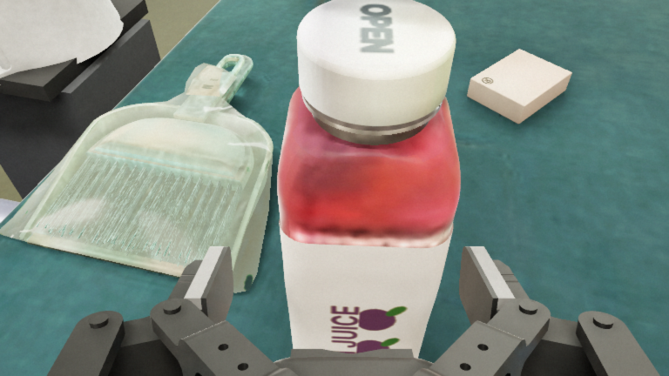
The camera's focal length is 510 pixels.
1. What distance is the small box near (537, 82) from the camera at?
About 42.3 cm from the camera.
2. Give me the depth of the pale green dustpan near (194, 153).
About 34.3 cm.
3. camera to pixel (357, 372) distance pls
I'd say 12.2 cm.
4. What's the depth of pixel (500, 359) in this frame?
Roughly 11.7 cm.
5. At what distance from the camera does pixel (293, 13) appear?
I'd estimate 55.1 cm.
